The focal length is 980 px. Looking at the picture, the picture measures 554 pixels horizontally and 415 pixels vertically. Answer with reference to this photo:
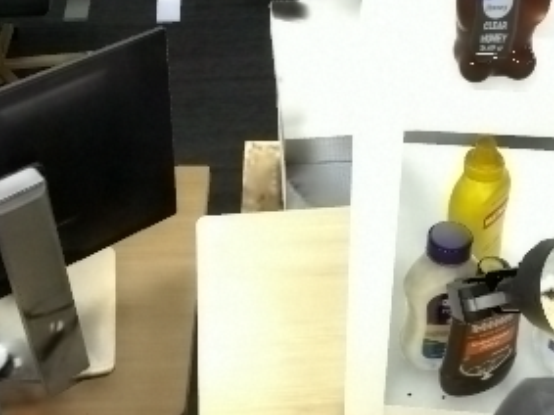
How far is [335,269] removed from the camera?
112.4 cm

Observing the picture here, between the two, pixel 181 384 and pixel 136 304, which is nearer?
pixel 181 384

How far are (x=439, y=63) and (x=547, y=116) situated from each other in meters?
0.084

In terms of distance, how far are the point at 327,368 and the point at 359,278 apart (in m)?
0.225

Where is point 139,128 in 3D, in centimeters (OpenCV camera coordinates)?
(-18.2, -10.6, 130.2)

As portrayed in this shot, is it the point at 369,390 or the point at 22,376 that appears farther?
the point at 22,376

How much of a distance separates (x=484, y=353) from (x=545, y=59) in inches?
12.48

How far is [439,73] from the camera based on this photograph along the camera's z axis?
0.695 meters

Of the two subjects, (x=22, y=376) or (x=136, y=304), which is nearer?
(x=22, y=376)

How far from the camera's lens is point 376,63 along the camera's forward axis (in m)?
0.706

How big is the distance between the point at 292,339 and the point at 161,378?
36.8 cm

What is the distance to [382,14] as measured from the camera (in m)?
0.753

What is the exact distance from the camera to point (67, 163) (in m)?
1.247

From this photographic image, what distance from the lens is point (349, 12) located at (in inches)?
62.44

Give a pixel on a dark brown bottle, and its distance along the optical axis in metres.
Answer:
(492, 40), 0.668 metres

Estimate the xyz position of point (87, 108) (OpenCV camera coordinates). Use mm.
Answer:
(-237, -123, 1219)

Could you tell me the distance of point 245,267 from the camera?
1.129 meters

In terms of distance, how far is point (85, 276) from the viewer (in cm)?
148.5
